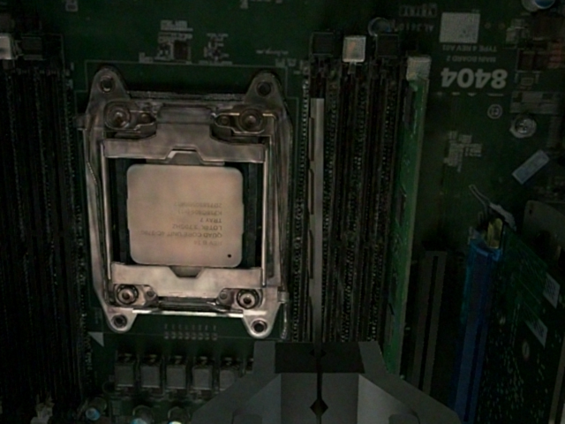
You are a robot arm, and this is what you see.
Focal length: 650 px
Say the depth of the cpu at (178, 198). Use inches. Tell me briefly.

Close to 9.3 inches.

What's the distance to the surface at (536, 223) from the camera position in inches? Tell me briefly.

8.4 inches.

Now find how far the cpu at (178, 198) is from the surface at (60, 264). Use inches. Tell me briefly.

~2.1 inches

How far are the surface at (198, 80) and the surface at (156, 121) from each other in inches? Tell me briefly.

Estimated: 0.8 inches.

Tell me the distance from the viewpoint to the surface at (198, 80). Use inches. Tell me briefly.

Depth: 9.1 inches.

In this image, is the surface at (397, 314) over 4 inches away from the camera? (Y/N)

Y.

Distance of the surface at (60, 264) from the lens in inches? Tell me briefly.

9.7 inches.

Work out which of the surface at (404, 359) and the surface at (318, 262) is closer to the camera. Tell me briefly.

The closer one is the surface at (318, 262).

